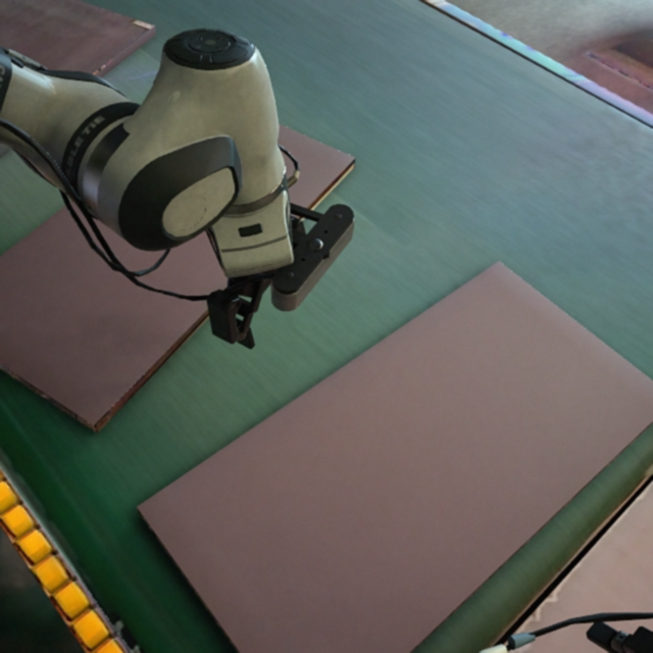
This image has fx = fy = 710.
<question>which is deeper the spot at pixel column 45, row 550 or the brown panel @ column 475, row 458</question>
<answer>brown panel @ column 475, row 458</answer>
<question>Is the spot at pixel column 122, row 572 nearer to the camera than the spot at pixel column 31, row 186, or the other way round?</question>
<answer>spot at pixel column 122, row 572</answer>
<question>Determine whether the spot at pixel column 10, row 232 is positioned at a distance of less than 260 centimeters from the camera. Reply YES or NO.</question>
<answer>YES</answer>
<question>Let me know the depth of the spot at pixel column 97, row 512. (in cm)</question>
<answer>80.5</answer>
<question>If I'm looking through this camera, how far away is the spot at pixel column 405, row 343 in cm?</question>
<answer>94.4</answer>
<question>What is the direct line distance between the brown panel @ column 475, row 458 and the spot at pixel column 15, row 202 in cm?</question>
<answer>79.3</answer>
<question>The spot at pixel column 15, row 202: more than 66 centimeters from the lens or not? Reply YES or NO.</question>
<answer>YES</answer>
<question>The spot at pixel column 122, row 572 is how far from the spot at pixel column 45, row 550 in cm?</question>
<answer>8.7</answer>
